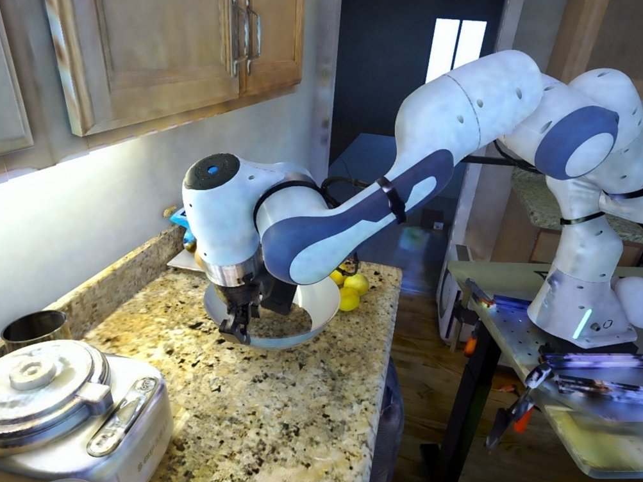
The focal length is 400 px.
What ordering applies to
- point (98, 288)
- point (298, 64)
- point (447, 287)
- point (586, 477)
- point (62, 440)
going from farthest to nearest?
1. point (447, 287)
2. point (586, 477)
3. point (298, 64)
4. point (98, 288)
5. point (62, 440)

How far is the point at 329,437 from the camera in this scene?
0.678 m

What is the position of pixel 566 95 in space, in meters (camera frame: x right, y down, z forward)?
(0.325, -0.193, 0.530)

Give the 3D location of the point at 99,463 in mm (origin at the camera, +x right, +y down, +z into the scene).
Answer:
(-269, 270, 483)

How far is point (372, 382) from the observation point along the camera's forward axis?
796mm

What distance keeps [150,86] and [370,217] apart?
0.299 m

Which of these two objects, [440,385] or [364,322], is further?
[440,385]

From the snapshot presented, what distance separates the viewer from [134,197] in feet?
3.178

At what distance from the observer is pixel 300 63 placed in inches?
37.94

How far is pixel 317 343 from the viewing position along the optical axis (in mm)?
887

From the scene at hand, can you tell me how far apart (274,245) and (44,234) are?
1.795 feet

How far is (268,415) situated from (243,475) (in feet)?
0.372

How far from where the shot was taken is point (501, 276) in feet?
3.953

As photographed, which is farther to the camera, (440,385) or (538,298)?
(440,385)

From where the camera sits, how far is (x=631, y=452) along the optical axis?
688mm

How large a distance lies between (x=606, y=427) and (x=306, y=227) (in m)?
0.707

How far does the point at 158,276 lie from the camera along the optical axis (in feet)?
3.543

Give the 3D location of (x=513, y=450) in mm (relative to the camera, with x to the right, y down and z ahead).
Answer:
(826, 900, 1716)

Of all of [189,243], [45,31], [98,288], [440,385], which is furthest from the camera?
[440,385]

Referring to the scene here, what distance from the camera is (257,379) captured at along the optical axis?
78.1cm

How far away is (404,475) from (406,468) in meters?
0.034

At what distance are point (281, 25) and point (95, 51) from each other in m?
0.539

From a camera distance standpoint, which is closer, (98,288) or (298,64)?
(98,288)
